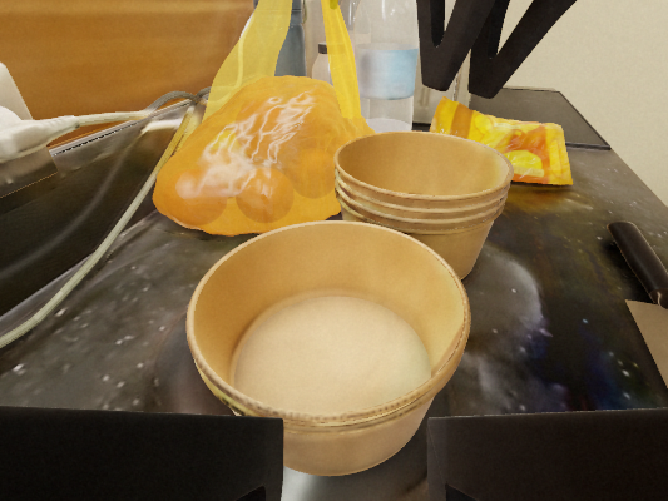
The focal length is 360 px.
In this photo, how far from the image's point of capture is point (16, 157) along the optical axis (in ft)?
0.746

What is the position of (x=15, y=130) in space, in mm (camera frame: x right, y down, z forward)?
(-187, -71, 223)

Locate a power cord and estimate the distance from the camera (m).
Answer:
[110,118], 0.282 m

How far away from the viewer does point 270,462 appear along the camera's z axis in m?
0.062

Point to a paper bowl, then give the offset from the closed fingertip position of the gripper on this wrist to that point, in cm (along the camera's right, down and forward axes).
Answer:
[285, 332], offset (-3.7, 1.4, 17.0)

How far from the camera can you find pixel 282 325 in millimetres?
248

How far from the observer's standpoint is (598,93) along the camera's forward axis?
150.8 centimetres

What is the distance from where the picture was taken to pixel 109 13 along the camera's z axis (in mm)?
347

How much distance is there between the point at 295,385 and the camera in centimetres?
21.0

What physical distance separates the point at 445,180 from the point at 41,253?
0.355m

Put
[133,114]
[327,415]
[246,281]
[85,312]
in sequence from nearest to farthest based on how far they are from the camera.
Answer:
1. [327,415]
2. [246,281]
3. [85,312]
4. [133,114]

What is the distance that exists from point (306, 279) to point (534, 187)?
344 millimetres

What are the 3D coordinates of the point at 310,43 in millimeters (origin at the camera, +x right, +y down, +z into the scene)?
(-34, -310, 539)

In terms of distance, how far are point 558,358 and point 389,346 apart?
11.4 centimetres

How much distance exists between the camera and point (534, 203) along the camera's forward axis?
0.406 metres

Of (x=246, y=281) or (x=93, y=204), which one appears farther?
(x=93, y=204)

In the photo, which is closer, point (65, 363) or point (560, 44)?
point (65, 363)

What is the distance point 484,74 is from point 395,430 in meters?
0.159

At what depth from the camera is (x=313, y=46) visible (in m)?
0.544
